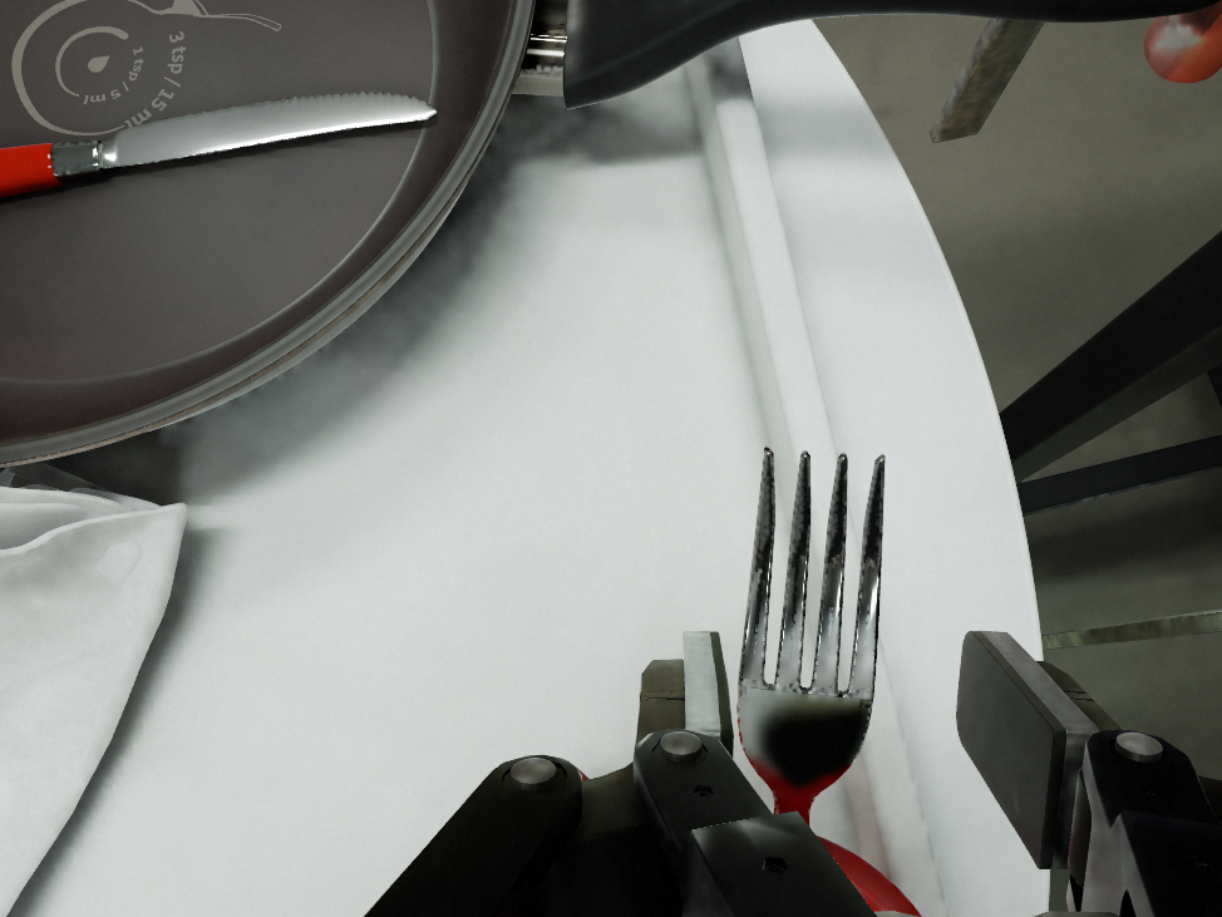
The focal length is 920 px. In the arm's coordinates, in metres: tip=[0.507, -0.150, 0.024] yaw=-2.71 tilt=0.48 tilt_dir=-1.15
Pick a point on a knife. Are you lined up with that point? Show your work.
Knife: pixel (80, 159)
Spot straight below the gripper: (763, 686)
Offset right in the image ≈ -0.220 m
Offset up in the image ≈ 0.170 m
Image right, in the arm's axes = (cos(yaw), sin(yaw)) = (cos(-2.71), sin(-2.71)) = (-0.908, -0.418)
Image up, in the arm's axes = (-sin(yaw), cos(yaw)) = (0.418, -0.908)
Move = offset right × image right + offset up × image up = -0.220 × (-0.908, -0.418) + 0.170 × (0.418, -0.908) = (0.271, -0.062) m
Goal = tip + move = (0.507, -0.150) + (0.271, -0.062) = (0.778, -0.212) m
Length of the move = √(0.271² + (-0.062)²) = 0.278 m
Lined up (within 0.02 m)? 0.278 ≥ 0.02, so no
